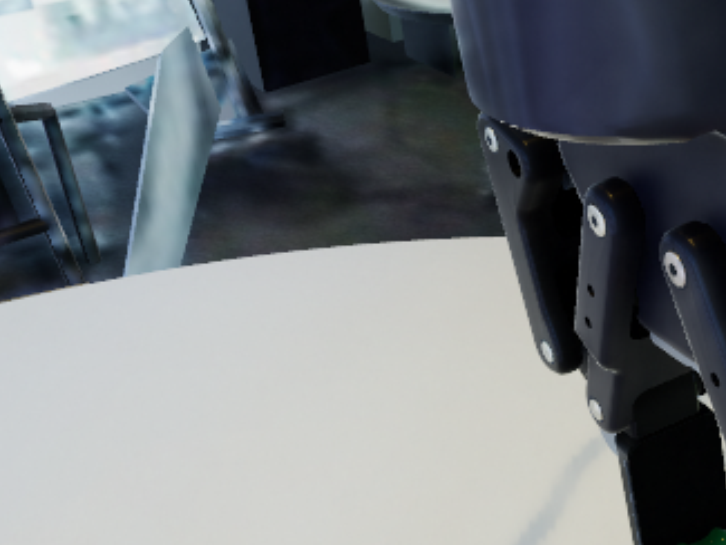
Q1. depth from camera for the spot at pixel x=606, y=228
I need it in centimeters. Round it.
A1. 21 cm.

Q2. Let me know the depth of the spot at pixel x=25, y=496. I need it in centimeters. Round it.
A2. 47 cm.

Q3. how far is the spot at pixel x=519, y=438 from the spot at pixel x=164, y=240 in real life
I need it in centimeters. Round it.
A3. 119 cm.

Q4. How far into the scene is the spot at pixel x=63, y=526, counting from the camera (centimeters)? Round it.
A4. 45 cm.

Q5. how far away is the spot at pixel x=579, y=32 from the spot at pixel x=63, y=526
I need it in centimeters. Round it.
A5. 34 cm.

Q6. Which is nearer to the camera, would you say: the spot at pixel x=579, y=32 or the spot at pixel x=445, y=521?
A6. The spot at pixel x=579, y=32.

Q7. How far does the spot at pixel x=519, y=438 lie from the point of view of this shot (centimeters)? Round it.
A7. 45 cm.

